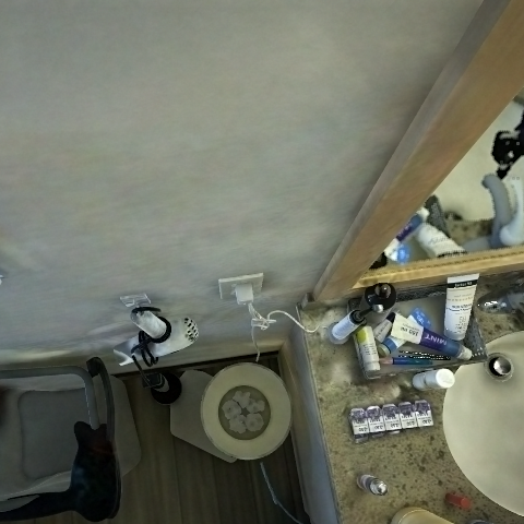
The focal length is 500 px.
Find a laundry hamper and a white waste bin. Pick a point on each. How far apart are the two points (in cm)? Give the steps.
Laundry hamper: at (63, 436), depth ≈ 149.4 cm
White waste bin: at (234, 417), depth ≈ 170.2 cm
Difference across the image ≈ 52.1 cm
Depth difference = 170.2 − 149.4 = 20.8 cm
Distance = √(difference across the image² + depth difference²) = √(52.1² + 20.8²) = 56.1 cm
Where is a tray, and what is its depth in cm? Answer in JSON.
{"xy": [409, 347], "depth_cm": 97.6}
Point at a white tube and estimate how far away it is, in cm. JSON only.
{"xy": [459, 305], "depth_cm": 92.2}
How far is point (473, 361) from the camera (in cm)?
90.8
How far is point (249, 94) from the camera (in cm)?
34.6
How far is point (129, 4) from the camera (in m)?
0.260
